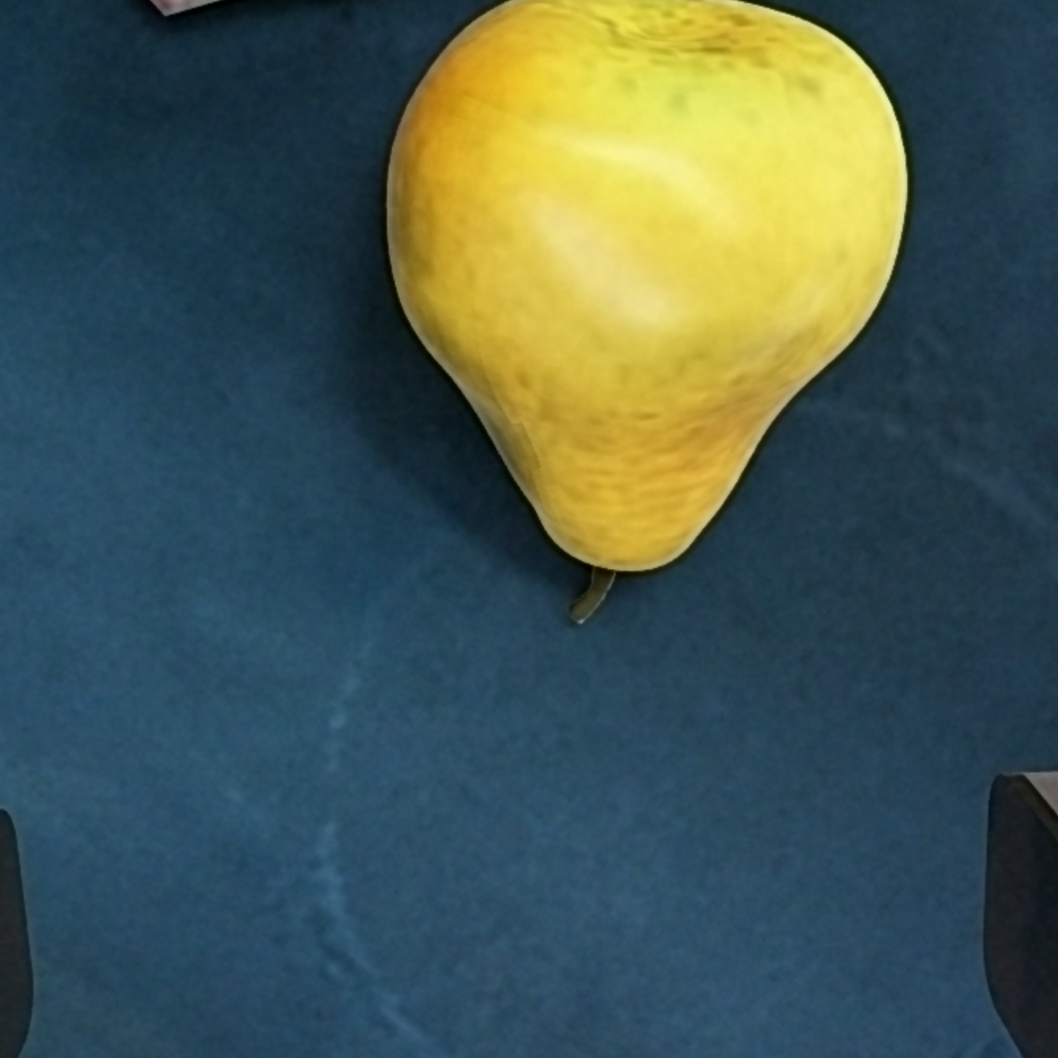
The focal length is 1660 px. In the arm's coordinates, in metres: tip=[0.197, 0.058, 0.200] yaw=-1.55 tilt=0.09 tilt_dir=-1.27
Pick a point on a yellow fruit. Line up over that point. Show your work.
Yellow fruit: at (708, 211)
Spot straight below the gripper: (424, 531)
Offset right in the image ≈ 0.035 m
Offset up in the image ≈ 0.055 m
Image right, in the arm's axes = (cos(yaw), sin(yaw)) = (cos(-1.55), sin(-1.55)) = (0.021, -1.000)
Image up, in the arm's axes = (-sin(yaw), cos(yaw)) = (1.000, 0.021)
Move = offset right × image right + offset up × image up = 0.035 × (0.021, -1.000) + 0.055 × (1.000, 0.021) = (0.056, -0.034) m
Target = tip + move = (0.197, 0.058) + (0.056, -0.034) = (0.253, 0.024) m
Distance to move = √(0.056² + (-0.034)²) = 0.066 m
Already lined up (within 0.02 m)? 0.066 ≥ 0.02, so no
